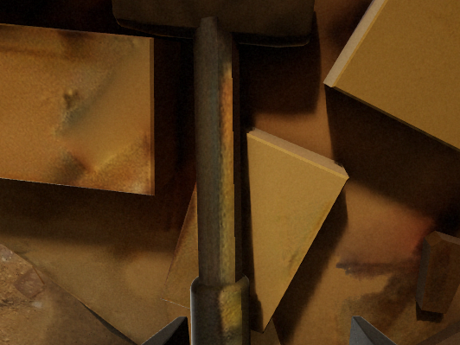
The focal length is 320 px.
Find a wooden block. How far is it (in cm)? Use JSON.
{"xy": [70, 91], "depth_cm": 15.3}
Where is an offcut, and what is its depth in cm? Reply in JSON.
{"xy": [442, 287], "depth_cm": 22.3}
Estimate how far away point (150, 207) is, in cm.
22.2
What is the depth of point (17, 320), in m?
1.308
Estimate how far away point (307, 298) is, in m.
0.246
